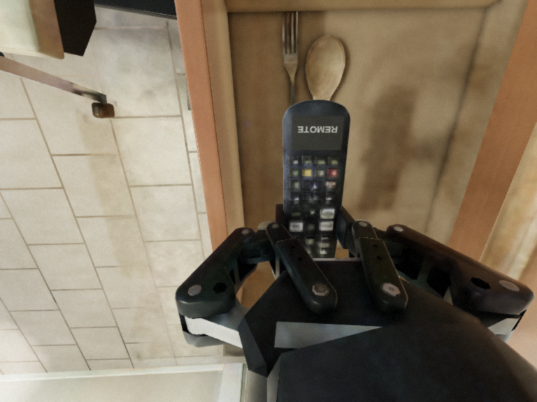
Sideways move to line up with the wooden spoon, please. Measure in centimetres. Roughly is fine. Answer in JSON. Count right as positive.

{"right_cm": 5}

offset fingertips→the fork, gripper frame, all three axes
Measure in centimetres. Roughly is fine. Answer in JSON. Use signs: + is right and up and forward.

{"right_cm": 0, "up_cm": 14, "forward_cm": 17}

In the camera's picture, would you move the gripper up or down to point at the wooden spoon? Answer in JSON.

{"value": "up"}

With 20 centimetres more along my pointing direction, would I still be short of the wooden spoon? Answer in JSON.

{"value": false}

